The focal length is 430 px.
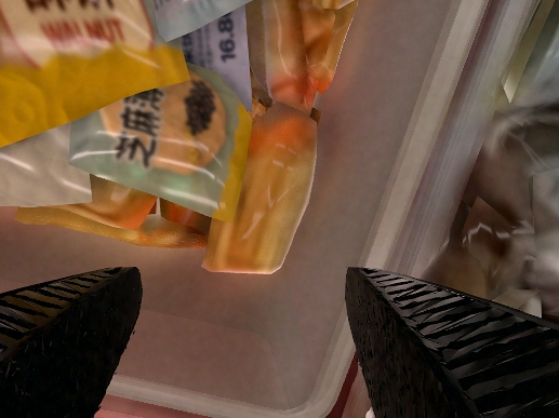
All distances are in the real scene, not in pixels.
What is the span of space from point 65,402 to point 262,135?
0.176 m

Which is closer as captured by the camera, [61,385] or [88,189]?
[61,385]

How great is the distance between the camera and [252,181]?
22.8 centimetres

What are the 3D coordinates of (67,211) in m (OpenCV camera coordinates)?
(-0.121, 0.001, 0.242)

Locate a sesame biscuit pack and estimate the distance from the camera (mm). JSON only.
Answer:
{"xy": [170, 130], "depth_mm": 205}

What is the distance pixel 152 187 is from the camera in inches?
8.11

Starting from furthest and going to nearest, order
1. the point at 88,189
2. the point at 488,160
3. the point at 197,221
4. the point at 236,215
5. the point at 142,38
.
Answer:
1. the point at 197,221
2. the point at 236,215
3. the point at 88,189
4. the point at 142,38
5. the point at 488,160

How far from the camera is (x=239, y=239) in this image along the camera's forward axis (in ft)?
0.779

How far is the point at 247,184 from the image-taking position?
23.0cm

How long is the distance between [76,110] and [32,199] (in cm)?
5.2

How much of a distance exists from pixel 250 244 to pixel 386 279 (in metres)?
0.157

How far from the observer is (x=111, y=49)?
0.615ft

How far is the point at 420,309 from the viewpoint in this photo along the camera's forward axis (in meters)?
0.070

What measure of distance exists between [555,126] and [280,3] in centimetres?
13.1

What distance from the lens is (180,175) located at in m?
0.207

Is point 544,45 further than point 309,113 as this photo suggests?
No

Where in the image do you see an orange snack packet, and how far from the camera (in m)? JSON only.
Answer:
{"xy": [252, 239], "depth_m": 0.236}

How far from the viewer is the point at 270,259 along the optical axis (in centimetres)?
24.2

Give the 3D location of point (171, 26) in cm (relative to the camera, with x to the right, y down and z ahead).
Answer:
(-4.9, -8.3, 19.2)
